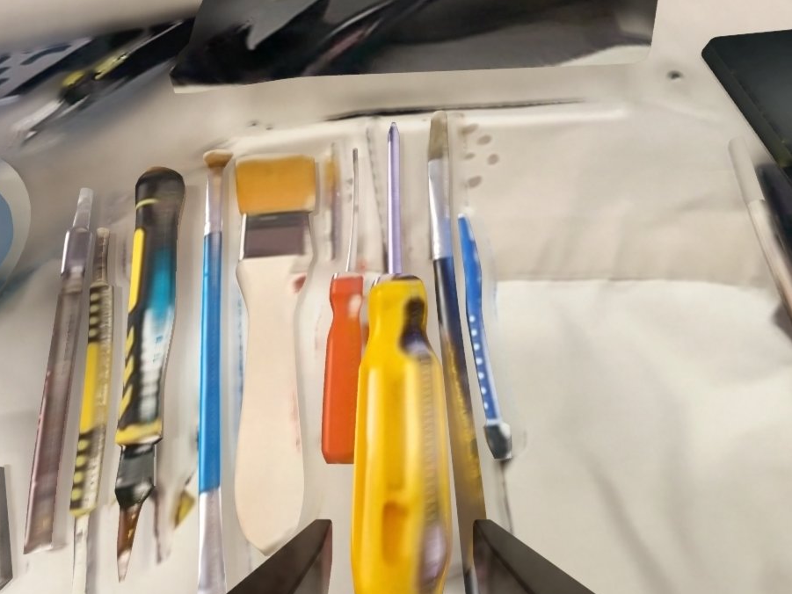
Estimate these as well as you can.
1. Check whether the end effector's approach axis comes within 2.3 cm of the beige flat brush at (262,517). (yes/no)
No
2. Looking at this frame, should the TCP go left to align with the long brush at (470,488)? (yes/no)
No
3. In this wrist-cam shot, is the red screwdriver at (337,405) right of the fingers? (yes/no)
No
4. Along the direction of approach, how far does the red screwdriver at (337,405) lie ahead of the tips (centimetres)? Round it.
3 cm
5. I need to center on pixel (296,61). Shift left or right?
Left
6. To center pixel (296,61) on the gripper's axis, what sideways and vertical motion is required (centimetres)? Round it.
Left 4 cm, then up 15 cm
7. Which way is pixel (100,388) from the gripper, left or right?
Left
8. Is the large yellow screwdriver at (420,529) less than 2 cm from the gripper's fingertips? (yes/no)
Yes
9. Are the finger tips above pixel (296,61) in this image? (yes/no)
No
